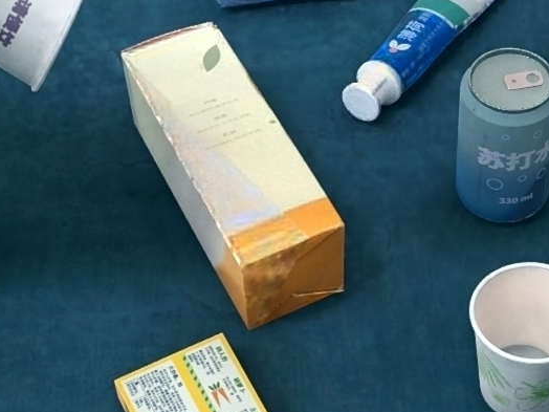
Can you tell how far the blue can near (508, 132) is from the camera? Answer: about 916 mm
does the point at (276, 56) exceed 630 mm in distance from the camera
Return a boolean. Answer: true
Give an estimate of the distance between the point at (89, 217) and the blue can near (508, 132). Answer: about 302 mm
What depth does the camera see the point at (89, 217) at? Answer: about 1018 mm
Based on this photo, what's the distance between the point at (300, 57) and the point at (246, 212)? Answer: about 221 mm
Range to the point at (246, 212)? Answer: about 923 mm
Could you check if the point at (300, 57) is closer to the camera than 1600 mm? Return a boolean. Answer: true
